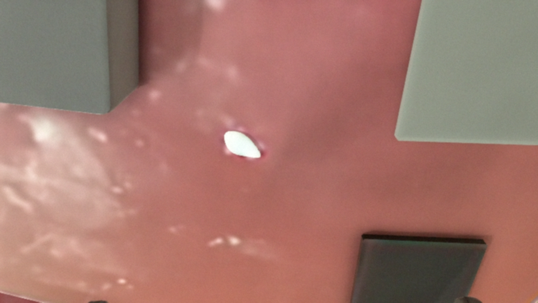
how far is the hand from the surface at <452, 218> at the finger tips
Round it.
3 inches

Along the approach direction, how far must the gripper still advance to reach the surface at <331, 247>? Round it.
2 inches

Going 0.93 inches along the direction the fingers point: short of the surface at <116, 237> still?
yes

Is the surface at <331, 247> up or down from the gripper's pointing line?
down

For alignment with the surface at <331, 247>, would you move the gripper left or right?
right

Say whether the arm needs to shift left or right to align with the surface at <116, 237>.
left

